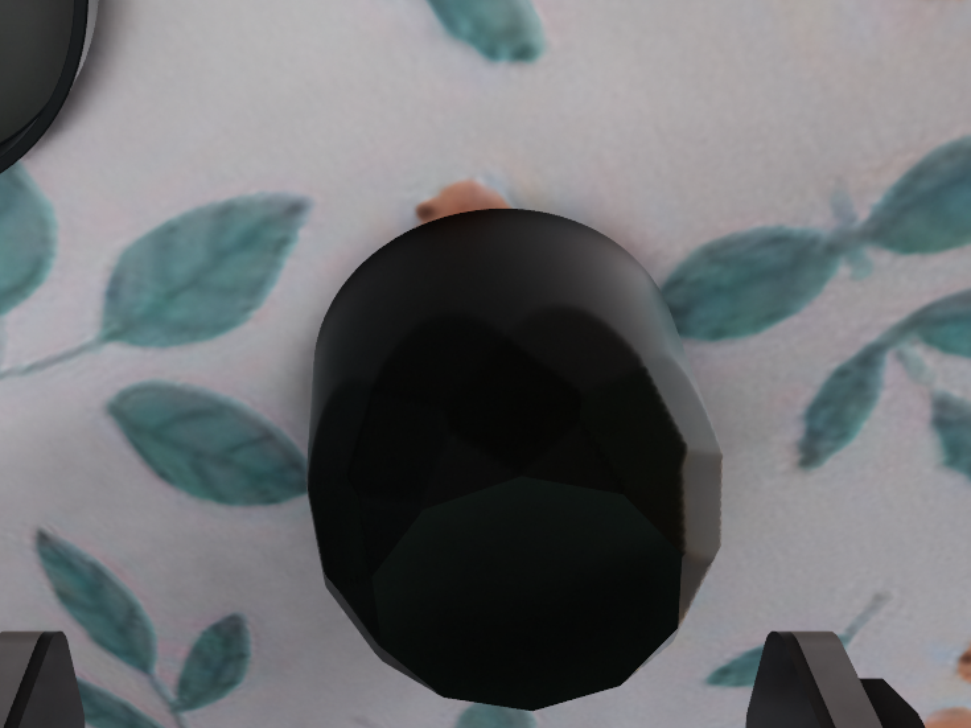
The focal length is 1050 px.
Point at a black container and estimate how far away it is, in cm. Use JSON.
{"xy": [554, 472], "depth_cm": 15.3}
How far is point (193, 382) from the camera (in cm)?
22.3
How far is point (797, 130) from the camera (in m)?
0.194
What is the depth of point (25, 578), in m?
0.251
